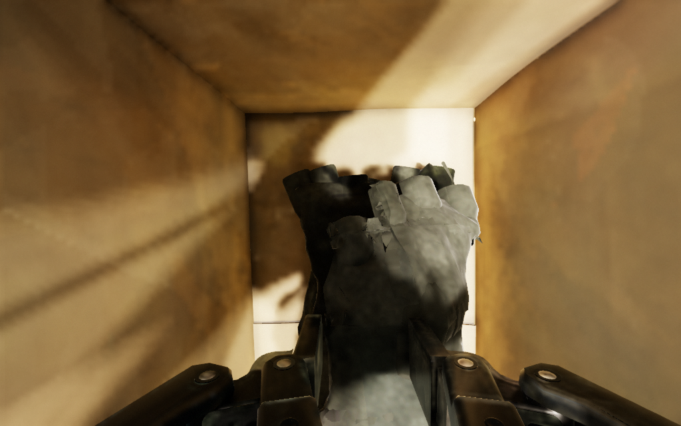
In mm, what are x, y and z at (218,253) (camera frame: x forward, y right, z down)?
(202, -76, 25)

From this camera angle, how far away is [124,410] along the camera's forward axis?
0.222ft

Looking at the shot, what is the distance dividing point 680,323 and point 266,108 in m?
0.25

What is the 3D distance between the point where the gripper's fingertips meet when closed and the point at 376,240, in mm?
40

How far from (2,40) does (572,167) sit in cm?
20.5

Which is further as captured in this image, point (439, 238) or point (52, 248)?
point (439, 238)

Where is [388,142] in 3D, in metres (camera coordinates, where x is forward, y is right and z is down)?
(0.259, 0.038, -0.056)

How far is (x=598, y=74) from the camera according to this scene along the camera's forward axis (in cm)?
13.3

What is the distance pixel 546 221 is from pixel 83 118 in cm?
20.6

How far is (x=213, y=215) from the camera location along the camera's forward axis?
0.641 ft

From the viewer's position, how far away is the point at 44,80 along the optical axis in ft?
0.30

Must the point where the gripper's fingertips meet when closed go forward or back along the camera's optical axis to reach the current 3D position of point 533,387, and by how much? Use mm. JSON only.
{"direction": "back", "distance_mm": 55}

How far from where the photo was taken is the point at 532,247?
18.4 centimetres

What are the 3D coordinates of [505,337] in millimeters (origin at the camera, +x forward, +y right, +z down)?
(216, 110, 83)

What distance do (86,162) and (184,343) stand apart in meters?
0.10

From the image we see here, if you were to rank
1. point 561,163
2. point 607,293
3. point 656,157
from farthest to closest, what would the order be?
1. point 561,163
2. point 607,293
3. point 656,157

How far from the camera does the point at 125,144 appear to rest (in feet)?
0.40

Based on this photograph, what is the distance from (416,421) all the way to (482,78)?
0.19 m

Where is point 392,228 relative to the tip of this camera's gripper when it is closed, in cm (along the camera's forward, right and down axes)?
(1.2, 1.4, -4.4)

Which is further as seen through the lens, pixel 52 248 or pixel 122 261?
pixel 122 261

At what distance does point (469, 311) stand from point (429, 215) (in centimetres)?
14.7

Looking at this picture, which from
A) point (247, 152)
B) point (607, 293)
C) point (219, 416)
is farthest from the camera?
point (247, 152)

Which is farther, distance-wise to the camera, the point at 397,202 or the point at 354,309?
the point at 397,202

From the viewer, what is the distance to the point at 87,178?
0.11 m

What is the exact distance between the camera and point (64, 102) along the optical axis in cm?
9.8

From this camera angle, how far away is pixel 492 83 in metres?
0.21

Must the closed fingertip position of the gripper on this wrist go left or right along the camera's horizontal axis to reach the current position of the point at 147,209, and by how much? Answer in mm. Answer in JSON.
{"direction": "left", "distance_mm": 90}
